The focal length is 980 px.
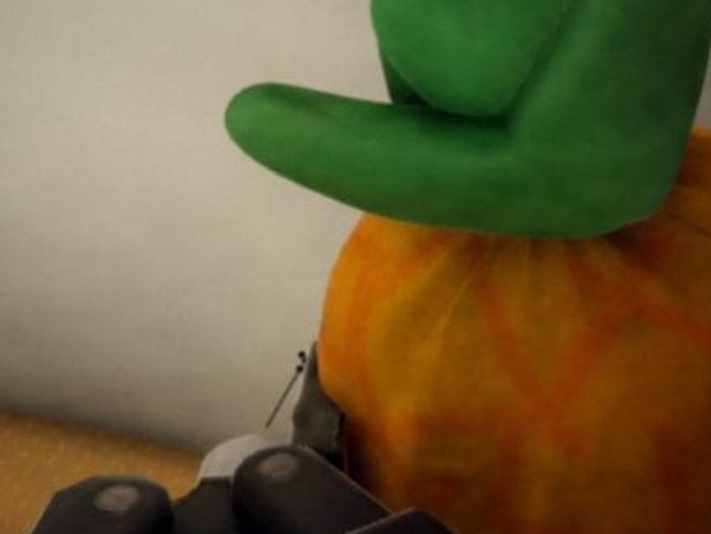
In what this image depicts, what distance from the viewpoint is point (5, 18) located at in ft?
0.592

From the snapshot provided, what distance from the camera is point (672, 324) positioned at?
0.357 ft

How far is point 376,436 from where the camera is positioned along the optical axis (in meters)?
0.129

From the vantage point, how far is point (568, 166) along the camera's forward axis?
10.6 cm

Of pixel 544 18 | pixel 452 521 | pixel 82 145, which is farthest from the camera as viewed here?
pixel 82 145

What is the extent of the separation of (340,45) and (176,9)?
3.1 cm

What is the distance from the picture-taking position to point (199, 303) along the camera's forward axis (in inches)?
9.03

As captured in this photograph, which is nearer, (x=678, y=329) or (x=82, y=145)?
(x=678, y=329)

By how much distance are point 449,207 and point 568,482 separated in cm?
3.4

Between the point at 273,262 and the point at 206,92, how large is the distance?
1.79 inches

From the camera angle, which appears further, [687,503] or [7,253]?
[7,253]

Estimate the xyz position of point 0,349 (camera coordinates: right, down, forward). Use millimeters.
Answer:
(-85, 20, 238)

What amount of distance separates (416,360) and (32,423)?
6.22 inches

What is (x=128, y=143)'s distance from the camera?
199 millimetres

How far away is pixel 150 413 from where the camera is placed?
0.837 ft

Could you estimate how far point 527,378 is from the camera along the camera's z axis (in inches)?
4.48

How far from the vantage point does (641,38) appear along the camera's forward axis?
9.3 cm

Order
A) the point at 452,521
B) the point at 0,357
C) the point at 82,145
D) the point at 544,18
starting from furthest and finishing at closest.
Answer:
the point at 0,357
the point at 82,145
the point at 452,521
the point at 544,18

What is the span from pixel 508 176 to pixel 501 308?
1.7cm

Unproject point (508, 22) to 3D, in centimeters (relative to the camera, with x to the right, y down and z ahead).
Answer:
(1.5, -2.5, 9.8)

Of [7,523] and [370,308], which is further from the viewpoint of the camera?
[7,523]

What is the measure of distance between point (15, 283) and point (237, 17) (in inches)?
3.36

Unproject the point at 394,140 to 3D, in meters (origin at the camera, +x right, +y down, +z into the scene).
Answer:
(0.004, -0.014, 0.108)
